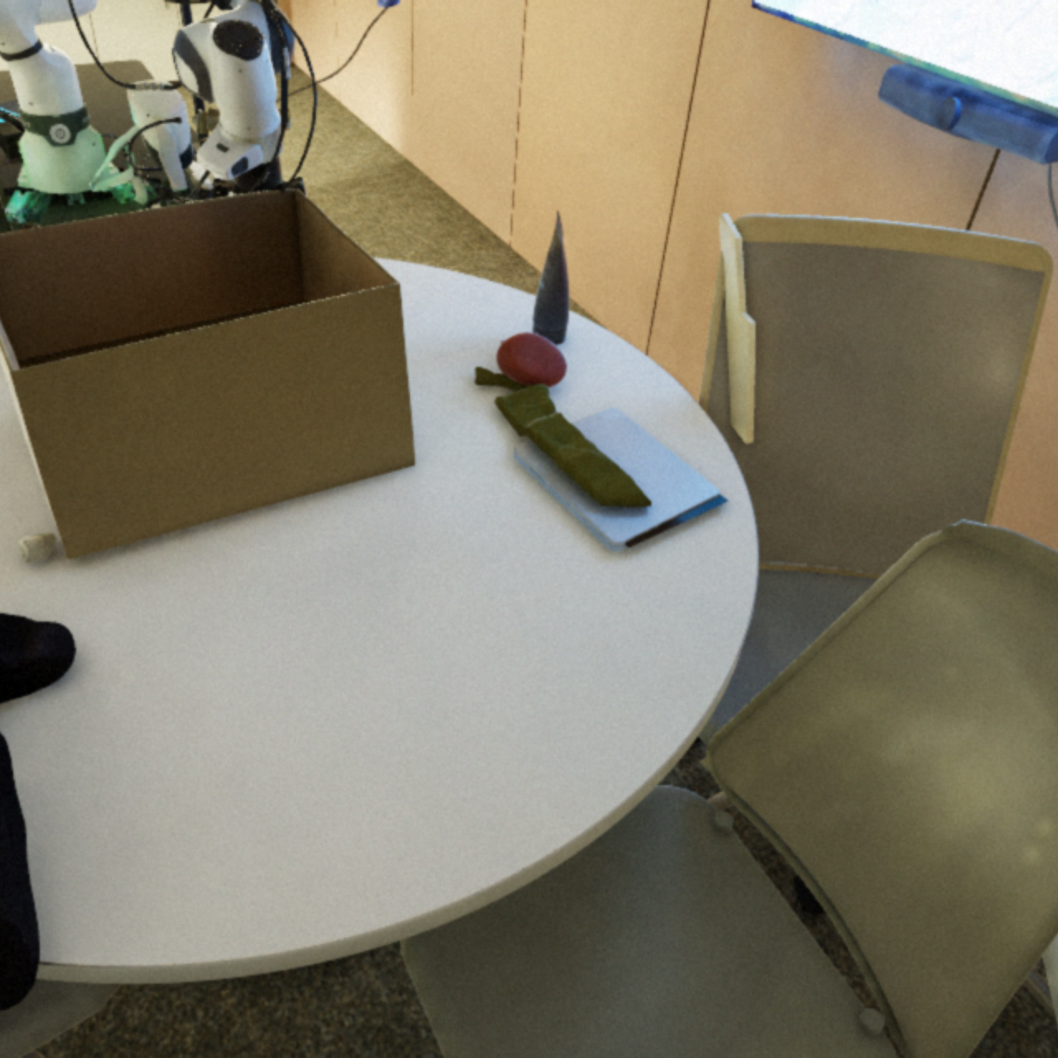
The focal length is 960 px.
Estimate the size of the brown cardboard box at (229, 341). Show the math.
True size ≈ 46.2 cm
Endpoints: (13, 400), (401, 295)
Size in pixels = sqrt((401 - 13)^2 + (400 - 295)^2) = 402 px
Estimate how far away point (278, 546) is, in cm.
120.8
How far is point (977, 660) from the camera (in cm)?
101.0
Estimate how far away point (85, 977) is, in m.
0.815
